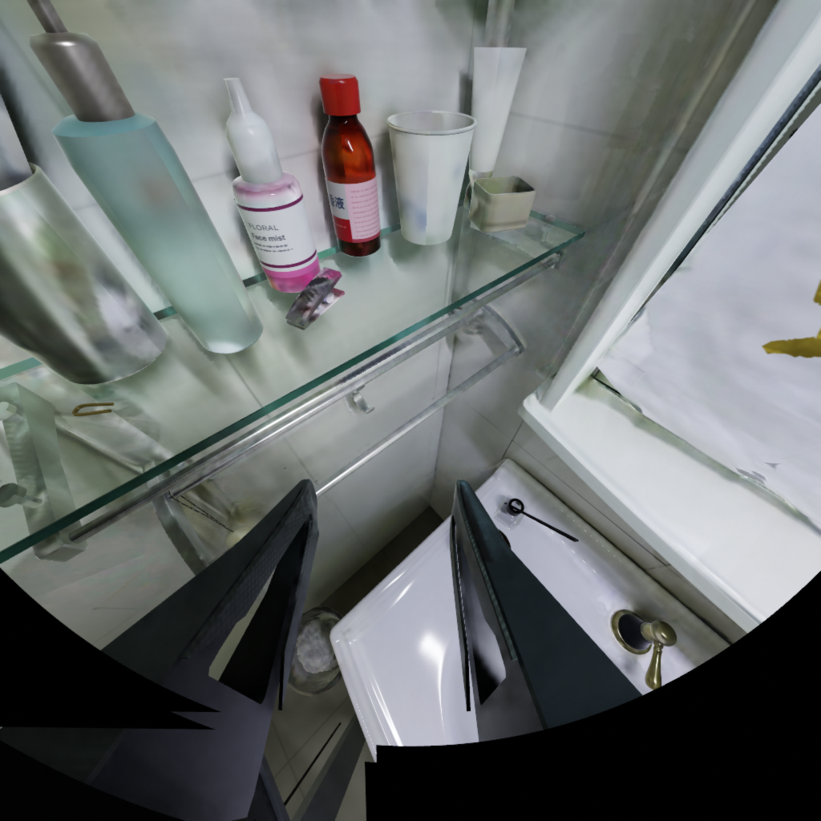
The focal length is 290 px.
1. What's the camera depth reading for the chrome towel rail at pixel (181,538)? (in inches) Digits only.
10.2
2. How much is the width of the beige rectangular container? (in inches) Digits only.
2.3
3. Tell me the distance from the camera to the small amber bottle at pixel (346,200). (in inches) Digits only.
8.9
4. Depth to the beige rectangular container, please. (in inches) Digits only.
10.7
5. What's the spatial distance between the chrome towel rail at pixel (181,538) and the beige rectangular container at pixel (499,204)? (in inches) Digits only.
16.3
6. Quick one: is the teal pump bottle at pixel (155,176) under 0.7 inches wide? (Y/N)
N
